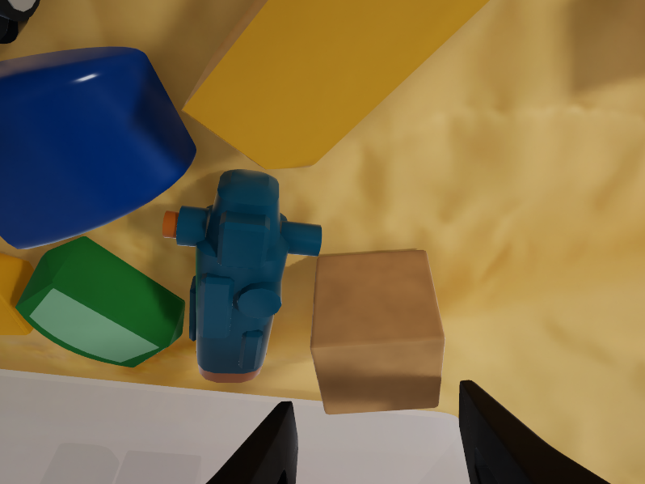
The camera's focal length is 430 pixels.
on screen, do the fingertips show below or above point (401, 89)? below
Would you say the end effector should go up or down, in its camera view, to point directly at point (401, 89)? up
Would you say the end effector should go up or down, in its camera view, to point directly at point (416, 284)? up
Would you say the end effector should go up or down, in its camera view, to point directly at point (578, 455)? down
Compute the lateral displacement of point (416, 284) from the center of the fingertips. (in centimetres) right by 1.0 cm
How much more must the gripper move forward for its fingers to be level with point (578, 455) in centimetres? around 6.9 cm
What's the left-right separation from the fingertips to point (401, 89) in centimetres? right by 0.5 cm
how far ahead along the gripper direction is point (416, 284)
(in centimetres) around 1.1 cm
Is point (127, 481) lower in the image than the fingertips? yes
